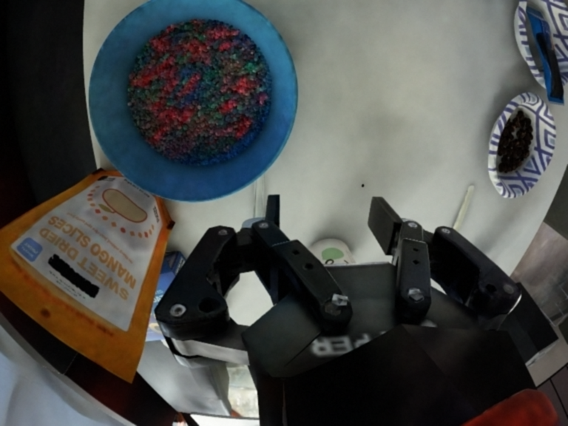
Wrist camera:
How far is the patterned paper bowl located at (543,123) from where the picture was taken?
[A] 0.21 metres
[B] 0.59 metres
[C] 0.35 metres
A
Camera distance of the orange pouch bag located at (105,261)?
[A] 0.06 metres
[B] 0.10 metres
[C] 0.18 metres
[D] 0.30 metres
C
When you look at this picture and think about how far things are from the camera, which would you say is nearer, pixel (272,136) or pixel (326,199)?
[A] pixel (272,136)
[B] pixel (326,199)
A
